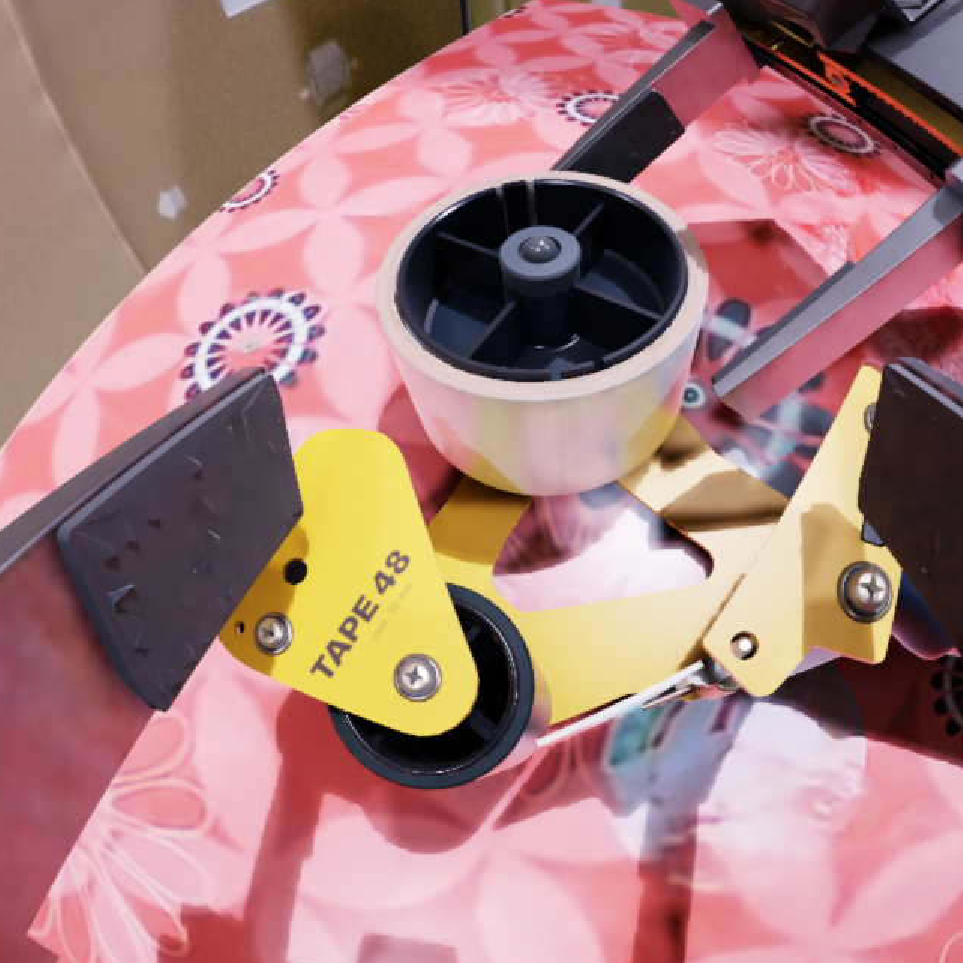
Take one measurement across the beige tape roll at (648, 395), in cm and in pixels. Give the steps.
True size ~ 8.1 cm
Edge pixels: (375, 291), (691, 366)
Size in pixels = sqrt((691 - 375)**2 + (366 - 291)**2) = 325 px
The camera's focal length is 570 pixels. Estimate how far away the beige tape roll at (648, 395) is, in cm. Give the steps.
Distance = focal length * true size / size in pixels = 570 * 8.1 / 325 = 14.2 cm
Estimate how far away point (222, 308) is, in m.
0.212
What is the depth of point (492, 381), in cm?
12.1
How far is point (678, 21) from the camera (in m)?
0.401
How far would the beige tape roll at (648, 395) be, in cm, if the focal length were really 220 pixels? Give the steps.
Distance = focal length * true size / size in pixels = 220 * 8.1 / 325 = 5.5 cm
